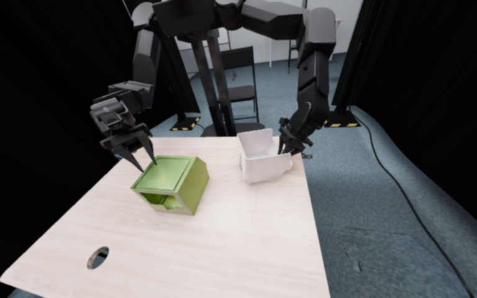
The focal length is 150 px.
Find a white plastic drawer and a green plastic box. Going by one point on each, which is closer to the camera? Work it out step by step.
White plastic drawer: pixel (256, 153), depth ≈ 56.1 cm
Green plastic box: pixel (165, 181), depth ≈ 37.5 cm
Comparison: 37.5 < 56.1
Closer to the camera: green plastic box
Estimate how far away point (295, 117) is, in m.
0.426
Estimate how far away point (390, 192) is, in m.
0.999
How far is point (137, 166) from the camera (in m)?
0.350
